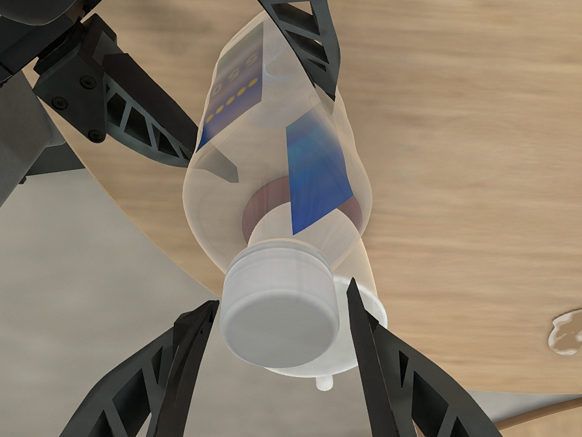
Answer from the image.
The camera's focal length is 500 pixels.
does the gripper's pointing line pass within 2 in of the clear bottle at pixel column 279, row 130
Yes.
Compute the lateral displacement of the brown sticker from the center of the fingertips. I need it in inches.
Right 10.6 in.
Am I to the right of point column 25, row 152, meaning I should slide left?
Yes.
